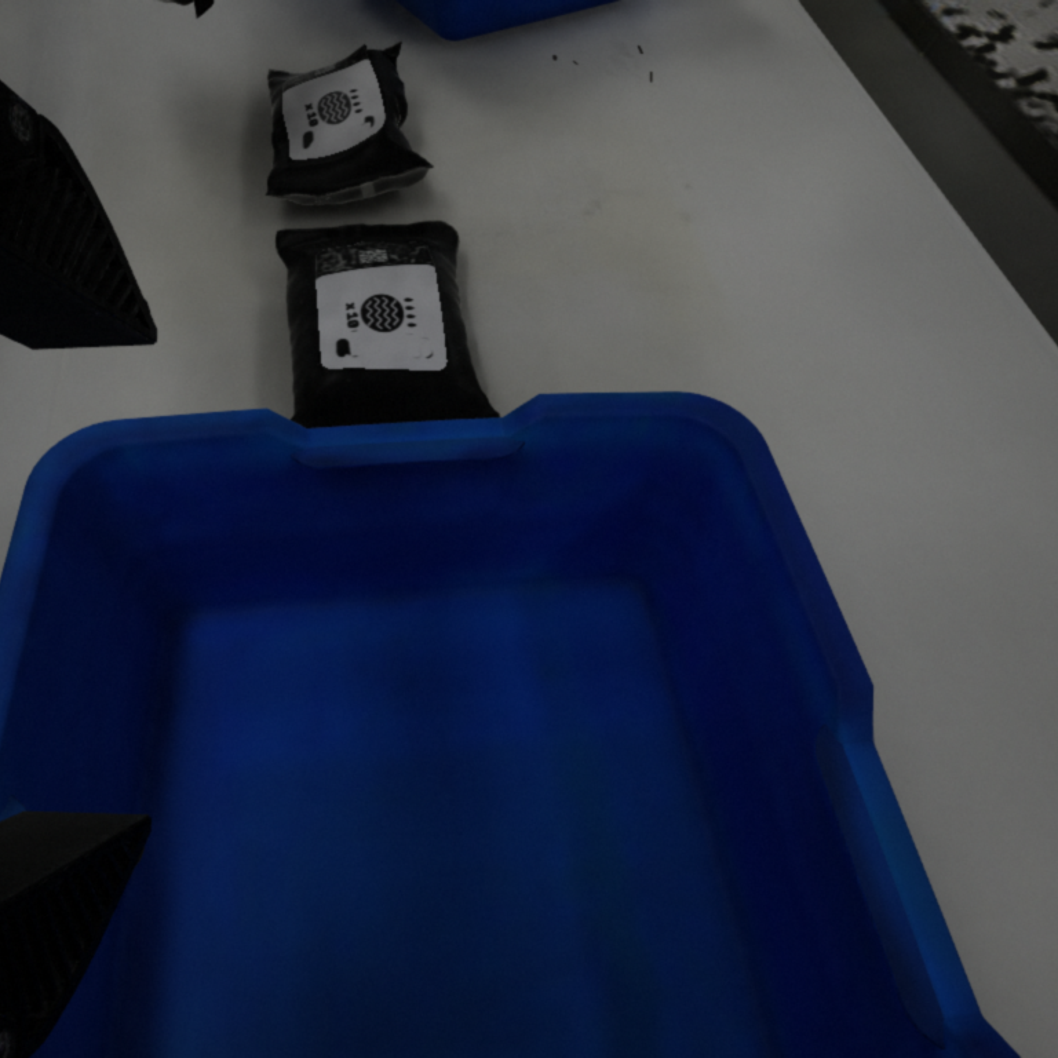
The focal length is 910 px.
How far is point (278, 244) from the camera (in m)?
0.445
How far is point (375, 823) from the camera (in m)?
0.298
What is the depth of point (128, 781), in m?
0.294
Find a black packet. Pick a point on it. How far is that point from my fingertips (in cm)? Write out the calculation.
Where the fingertips would meet: pixel (136, 576), depth ≈ 19.4 cm
Black packet: pixel (369, 157), depth ≈ 47.4 cm
Ahead = object depth - fingertip depth = 47.4 - 19.4 = 28.0 cm
Right of the fingertips ≈ 2.5 cm
Down from the fingertips ≈ -20.4 cm
Straight-line distance = sqrt(ahead^2 + right^2 + down^2) = sqrt(28.0^2 + 2.5^2 + (-20.4)^2) = 34.7 cm
